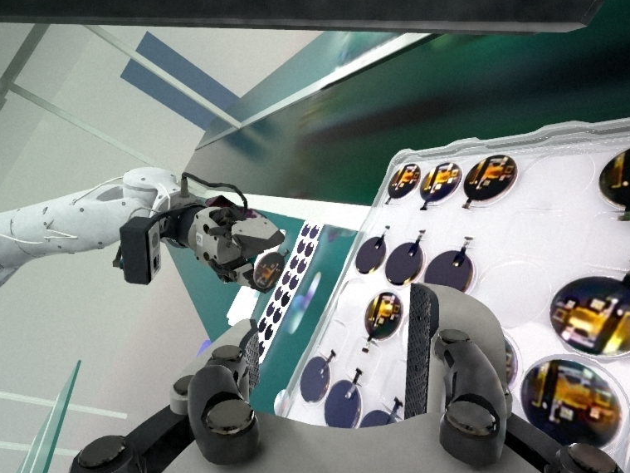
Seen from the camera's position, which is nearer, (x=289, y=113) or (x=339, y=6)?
(x=339, y=6)

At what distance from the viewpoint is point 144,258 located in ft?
1.15

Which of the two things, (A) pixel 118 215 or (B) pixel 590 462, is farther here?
(A) pixel 118 215

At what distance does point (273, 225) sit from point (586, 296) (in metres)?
0.31

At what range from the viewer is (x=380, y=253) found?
0.35 meters

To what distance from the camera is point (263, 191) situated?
1.29 meters

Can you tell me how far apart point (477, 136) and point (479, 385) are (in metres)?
0.56

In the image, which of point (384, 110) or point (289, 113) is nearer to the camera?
point (384, 110)

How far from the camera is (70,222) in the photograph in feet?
1.57

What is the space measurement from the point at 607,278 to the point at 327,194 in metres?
0.70

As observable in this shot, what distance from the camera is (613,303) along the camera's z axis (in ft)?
0.60

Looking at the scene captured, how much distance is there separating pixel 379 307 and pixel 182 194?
0.31 metres

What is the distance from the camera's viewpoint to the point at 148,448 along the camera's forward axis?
75 millimetres

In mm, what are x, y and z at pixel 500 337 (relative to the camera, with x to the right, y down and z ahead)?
(52, 28, 94)

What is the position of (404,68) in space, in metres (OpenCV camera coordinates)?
(0.223, -0.419, 0.840)

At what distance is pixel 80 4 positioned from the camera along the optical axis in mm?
26

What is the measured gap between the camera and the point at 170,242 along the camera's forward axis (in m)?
0.46
